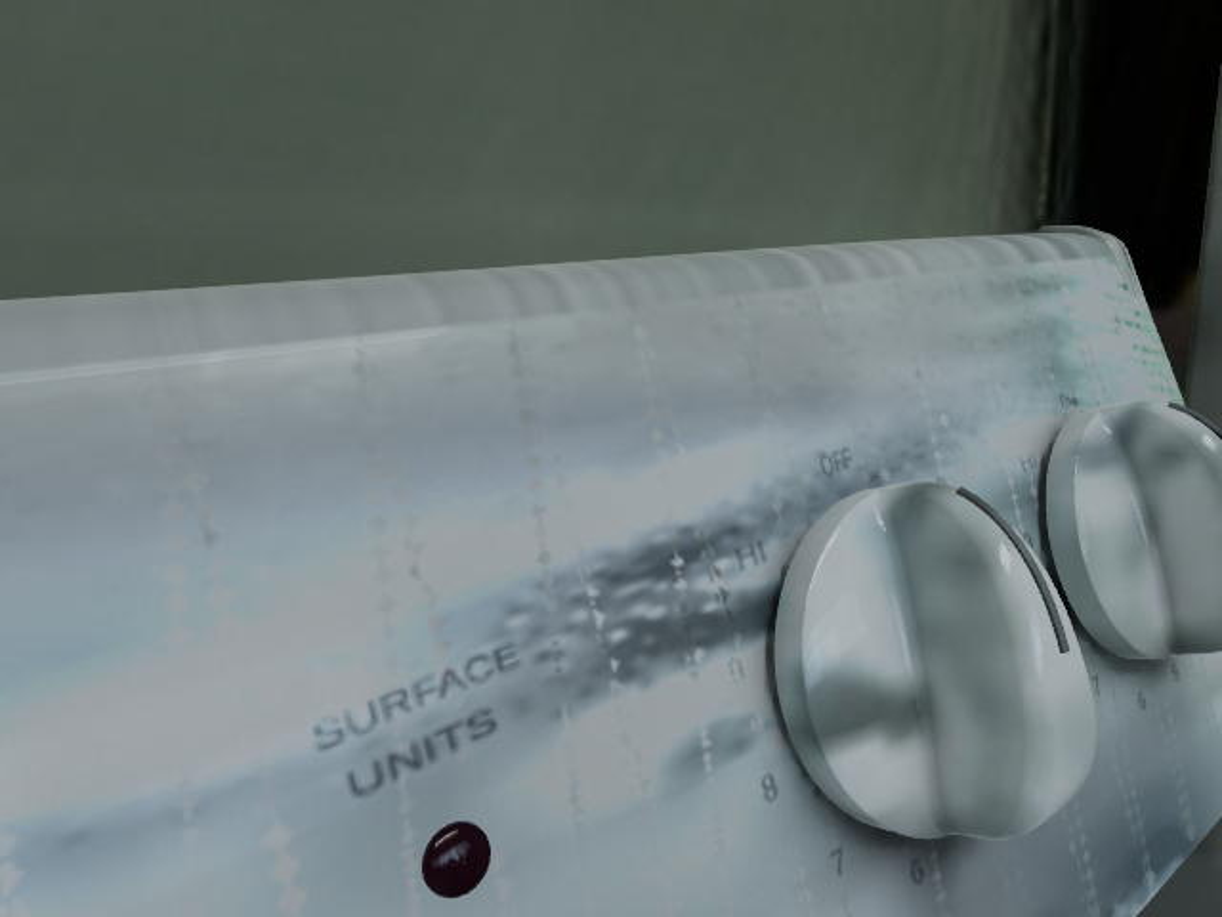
**Question:** From this photo, how wide is the stove knob at <986, 736>?
[A] 0.004m [B] 0.038m [C] 0.018m [D] 0.009m
**Answer:** [B] 0.038m

